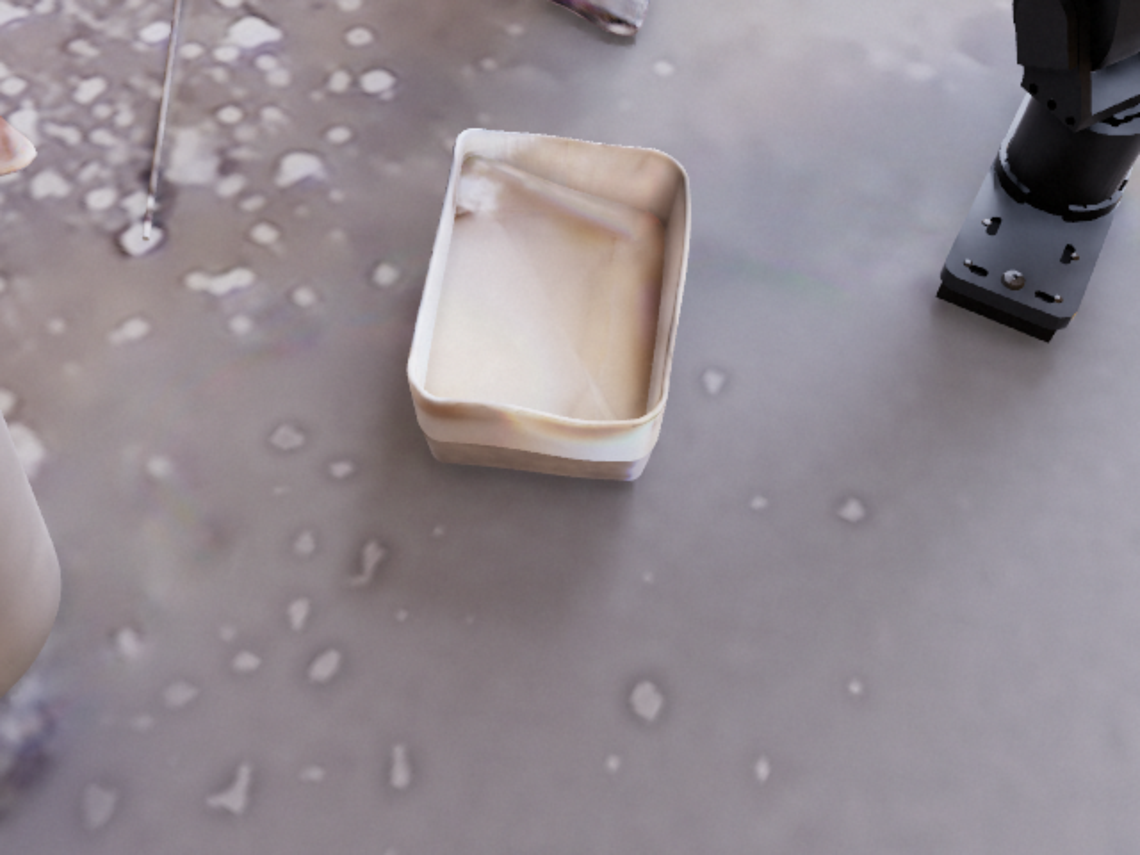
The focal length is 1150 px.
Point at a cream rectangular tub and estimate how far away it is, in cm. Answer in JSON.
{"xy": [572, 264], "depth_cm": 57.8}
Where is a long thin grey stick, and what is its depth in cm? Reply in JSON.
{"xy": [164, 104], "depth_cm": 68.1}
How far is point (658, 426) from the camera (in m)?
0.51
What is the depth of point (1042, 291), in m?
0.59
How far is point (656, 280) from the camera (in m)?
0.59
